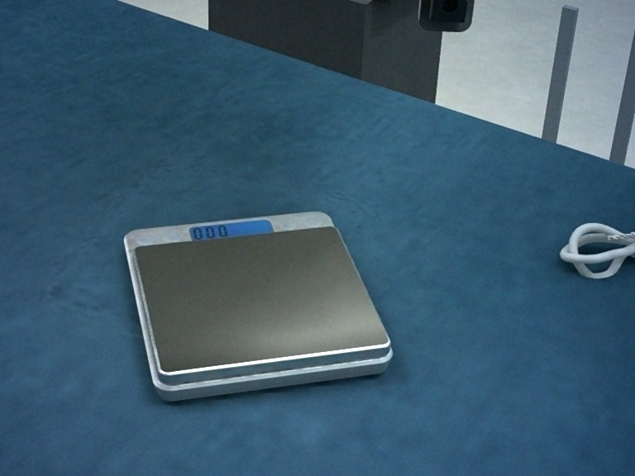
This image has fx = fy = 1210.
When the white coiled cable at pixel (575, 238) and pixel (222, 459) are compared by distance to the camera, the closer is pixel (222, 459).
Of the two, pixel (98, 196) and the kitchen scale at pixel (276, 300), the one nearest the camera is the kitchen scale at pixel (276, 300).
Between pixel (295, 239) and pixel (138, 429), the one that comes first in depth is pixel (138, 429).
